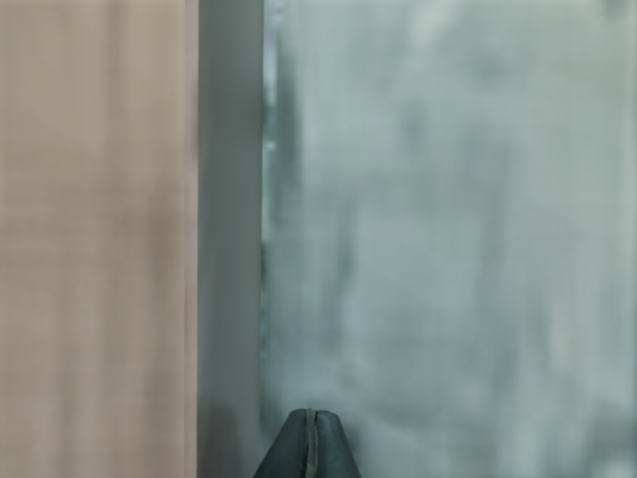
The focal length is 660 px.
farther from camera: the surface at (90, 142) or the surface at (245, 425)?
Answer:
That would be the surface at (245, 425).
Give the depth of the surface at (230, 31) relative to the camera. (in mm)
Answer:
Estimated at 81 mm.
Guess how far the surface at (75, 189) is from the lens. (in mm)
Answer:
I'd estimate 73 mm.
Work out how far the surface at (223, 111) is from the camera's viewpoint. (in mm)
Answer:
Somewhere near 80 mm.
Using depth, how far is the surface at (245, 425) from the surface at (230, 31) in mm?
Answer:
Somewhere around 54 mm.
